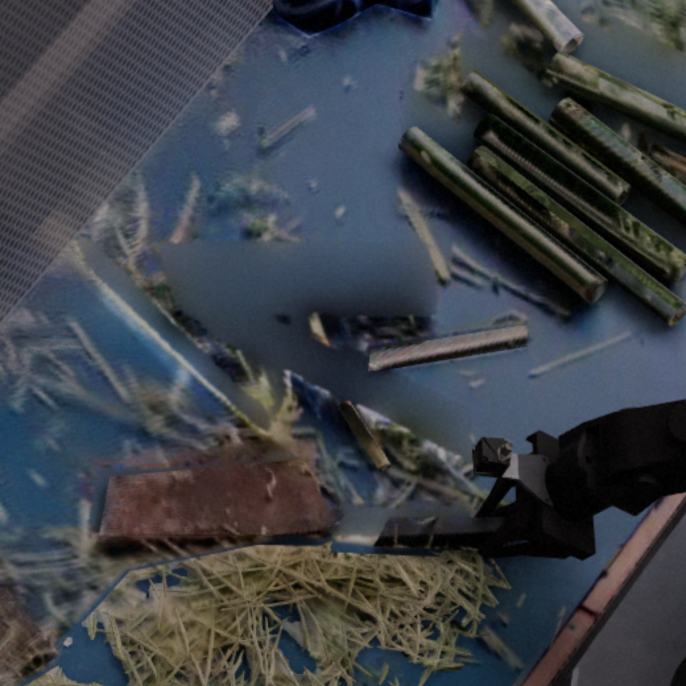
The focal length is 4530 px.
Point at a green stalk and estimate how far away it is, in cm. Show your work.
Position in the image: (574, 157)
Edges: (465, 78), (626, 198)
Size in the image = √((626 - 465)² + (198 - 78)²) = 201 px
True size ≈ 18.7 cm
Distance from the camera = focal length · true size / size in the image = 4530 · 18.7 / 201 = 421.4 cm
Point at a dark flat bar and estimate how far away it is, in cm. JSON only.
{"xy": [395, 527], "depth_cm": 392.3}
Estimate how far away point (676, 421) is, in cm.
377.0
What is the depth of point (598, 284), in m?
4.04
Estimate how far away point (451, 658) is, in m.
3.87
